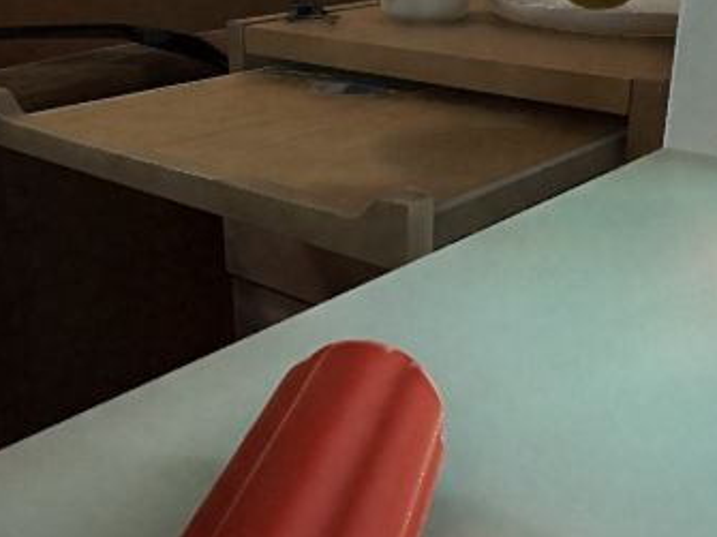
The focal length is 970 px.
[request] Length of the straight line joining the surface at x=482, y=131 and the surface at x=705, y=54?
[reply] 293 millimeters
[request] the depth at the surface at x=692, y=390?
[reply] 193 millimeters
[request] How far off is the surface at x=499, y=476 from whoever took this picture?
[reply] 166 millimeters
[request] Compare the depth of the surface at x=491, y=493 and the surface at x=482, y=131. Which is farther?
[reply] The surface at x=482, y=131
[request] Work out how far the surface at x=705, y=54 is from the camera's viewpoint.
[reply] 344 millimeters
